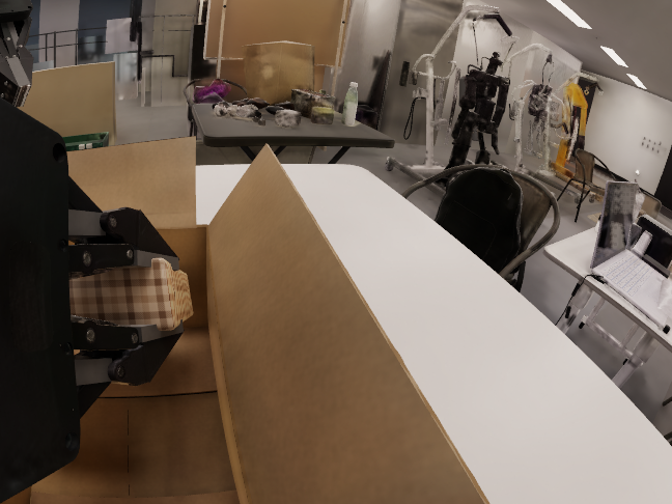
Could you work out the distance between the surface at 157,403 and the laptop at 619,261 (m)?
Answer:
1.133
Which is the more faraway one, the surface at 157,403 or the laptop at 619,261?
Answer:
laptop at 619,261
Which is nearer to us in this shot, the surface at 519,241 or the surface at 579,498?
Answer:
surface at 579,498
Which one is more distant from the lens: the surface at 162,409 or the surface at 291,370?
Answer:
surface at 162,409
Which one is more distant from the lens: the surface at 336,429 or the surface at 287,130?
Answer:
surface at 287,130
How far are the surface at 579,498 and the surface at 336,429 from each other (m)?
Answer:
0.259
How far would I have to move to get from the surface at 291,370 to the surface at 287,130 in a straight line (m)?
Answer:
1.213
